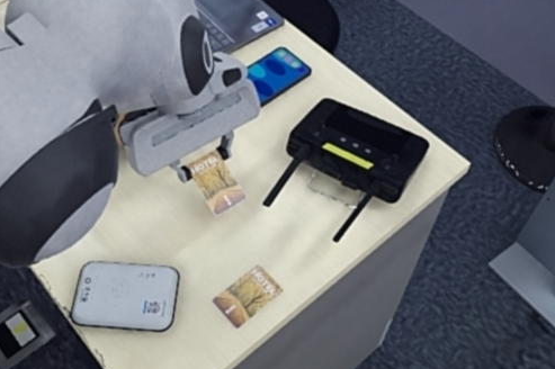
**Question:** What's the minimum gripper opening that fits around the brown card at column 239, row 294?
**Answer:** 0.053 m.

**Question:** From end to end, how long is the brown card at column 239, row 294?
**Answer:** 0.084 m.

**Question:** Would the card reader at column 115, row 307 make it through a 0.2 m-wide passage? True or false?
**Answer:** True.

**Question:** For my lab report, what is the width of the card at column 213, row 190?
**Answer:** 0.054 m.

**Question:** If I set the card at column 213, row 190 beside the card reader at column 115, row 307, which one is bigger?
**Answer:** The card reader.

**Question:** Tell me how far into the scene the card reader at column 115, row 307 sits, measured from the camera.
**Answer:** 0.915 m.

